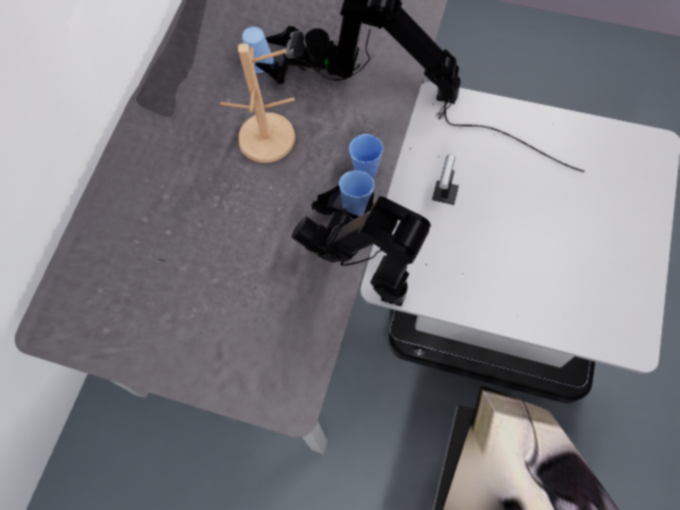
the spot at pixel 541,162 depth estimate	1.72 metres.
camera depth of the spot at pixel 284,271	1.62 metres.
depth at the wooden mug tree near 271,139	1.76 metres.
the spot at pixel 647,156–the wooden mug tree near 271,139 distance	1.01 metres.
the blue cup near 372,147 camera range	1.67 metres.
